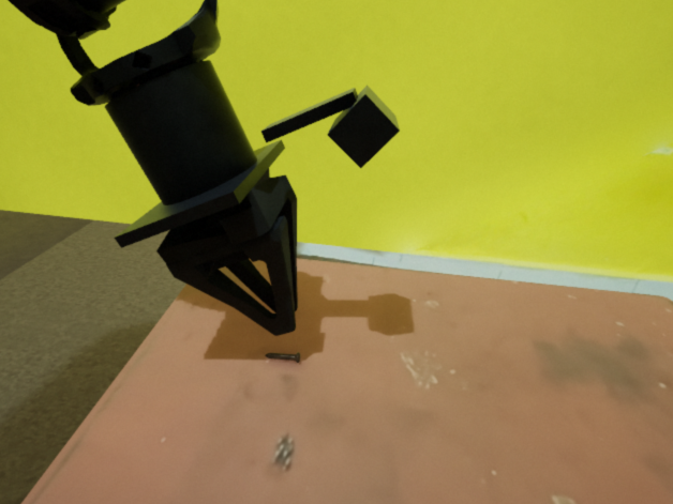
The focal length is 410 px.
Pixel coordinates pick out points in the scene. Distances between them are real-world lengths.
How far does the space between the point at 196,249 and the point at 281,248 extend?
4.4 cm

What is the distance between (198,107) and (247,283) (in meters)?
0.118

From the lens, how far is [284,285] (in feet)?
0.738

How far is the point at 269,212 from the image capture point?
0.676ft

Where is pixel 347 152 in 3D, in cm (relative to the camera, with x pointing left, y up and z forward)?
(-0.5, 4.6, 18.8)

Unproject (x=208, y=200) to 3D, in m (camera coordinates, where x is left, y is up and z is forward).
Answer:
(0.056, 0.022, 0.174)

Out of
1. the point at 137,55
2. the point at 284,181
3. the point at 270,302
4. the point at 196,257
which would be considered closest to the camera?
the point at 137,55

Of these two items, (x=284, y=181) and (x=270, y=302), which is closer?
(x=284, y=181)

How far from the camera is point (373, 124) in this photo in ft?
0.597

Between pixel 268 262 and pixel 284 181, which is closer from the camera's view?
pixel 268 262

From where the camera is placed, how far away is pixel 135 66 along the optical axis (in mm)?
173

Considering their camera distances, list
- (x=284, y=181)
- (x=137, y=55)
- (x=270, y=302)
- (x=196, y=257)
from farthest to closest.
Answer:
1. (x=270, y=302)
2. (x=284, y=181)
3. (x=196, y=257)
4. (x=137, y=55)

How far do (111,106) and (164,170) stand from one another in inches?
1.41

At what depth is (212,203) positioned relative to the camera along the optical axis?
174 mm

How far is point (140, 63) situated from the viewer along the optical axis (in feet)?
0.571

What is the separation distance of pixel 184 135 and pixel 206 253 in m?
0.058

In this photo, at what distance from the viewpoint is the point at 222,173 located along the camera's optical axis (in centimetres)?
19.8

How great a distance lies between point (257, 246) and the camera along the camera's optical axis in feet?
0.661

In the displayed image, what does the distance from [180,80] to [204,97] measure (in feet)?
0.040

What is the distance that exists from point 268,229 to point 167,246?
0.187ft

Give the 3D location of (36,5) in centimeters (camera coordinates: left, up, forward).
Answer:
(13.0, 10.7, 17.2)

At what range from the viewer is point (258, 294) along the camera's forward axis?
0.268m
